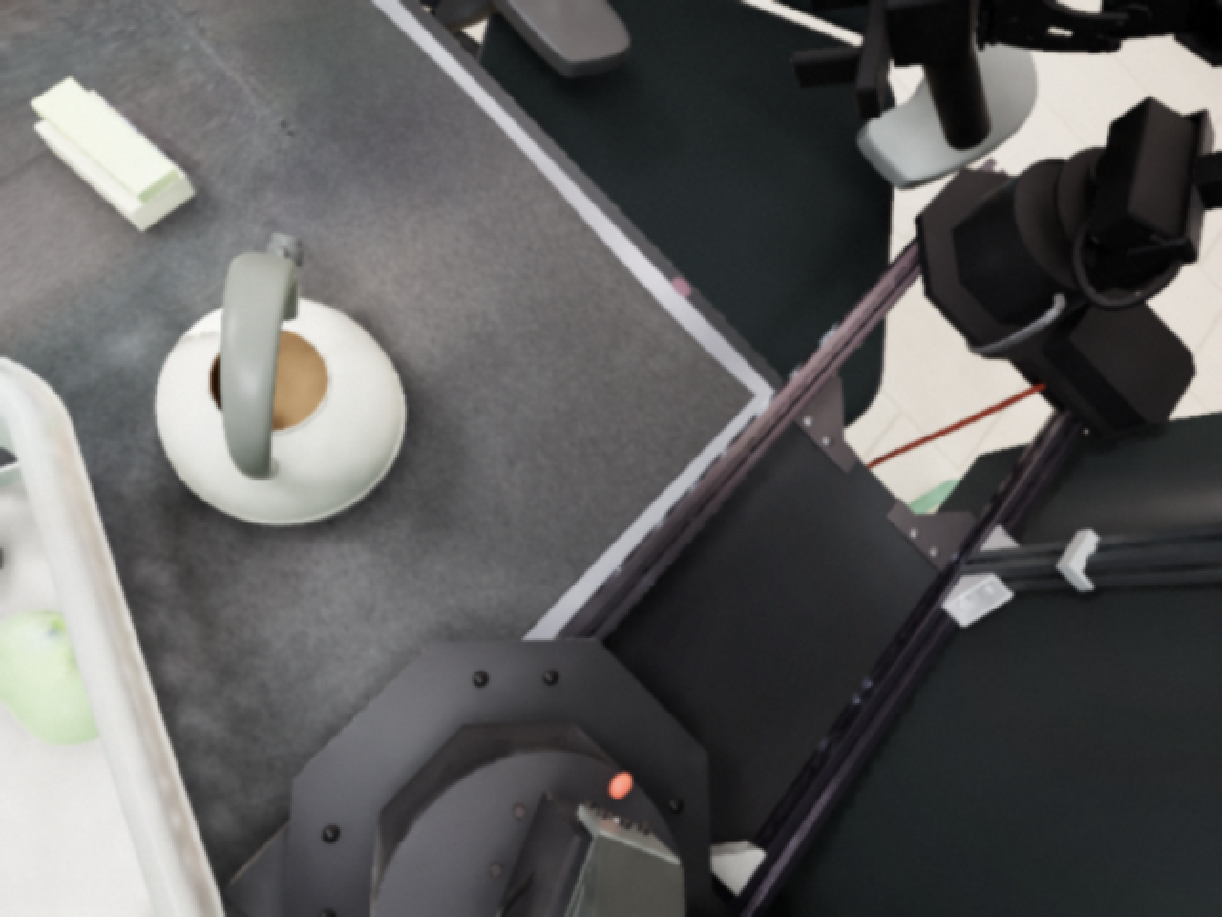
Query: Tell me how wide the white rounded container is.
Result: 4.6 inches
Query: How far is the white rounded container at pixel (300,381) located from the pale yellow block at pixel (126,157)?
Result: 5.8 inches
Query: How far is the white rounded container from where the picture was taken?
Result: 16.0 inches
